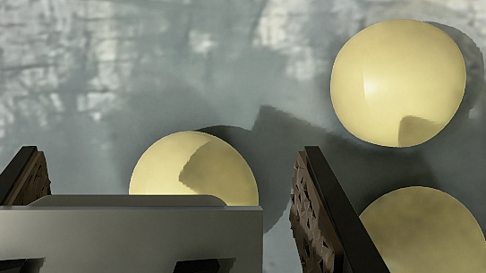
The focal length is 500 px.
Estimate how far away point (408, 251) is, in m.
0.206
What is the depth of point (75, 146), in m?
0.246
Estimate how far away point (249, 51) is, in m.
0.244
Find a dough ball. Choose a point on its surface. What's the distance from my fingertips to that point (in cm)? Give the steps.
Where the fingertips would meet: at (171, 186), depth ~ 14.8 cm
Dough ball: at (385, 61), depth ~ 20.7 cm
Forward = object depth - fingertip depth = 20.7 - 14.8 = 5.9 cm
Right of the fingertips ~ 8.5 cm
Down from the fingertips ~ -4.9 cm
Straight-line distance = sqrt(forward**2 + right**2 + down**2) = sqrt(5.9**2 + 8.5**2 + (-4.9)**2) = 11.4 cm
